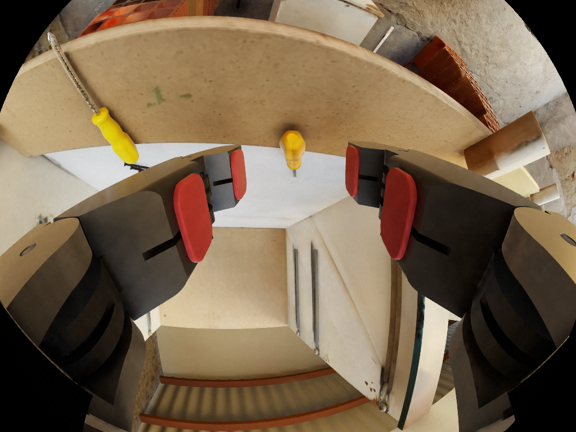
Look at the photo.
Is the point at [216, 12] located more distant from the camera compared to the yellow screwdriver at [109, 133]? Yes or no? Yes.
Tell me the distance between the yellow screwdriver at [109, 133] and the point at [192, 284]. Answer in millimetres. 877 millimetres.
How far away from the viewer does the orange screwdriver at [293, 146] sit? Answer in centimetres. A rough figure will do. 18 centimetres.
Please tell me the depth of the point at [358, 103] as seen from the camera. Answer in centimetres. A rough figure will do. 15 centimetres.
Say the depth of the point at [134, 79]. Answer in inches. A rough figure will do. 4 inches.
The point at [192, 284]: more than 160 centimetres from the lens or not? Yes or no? No.
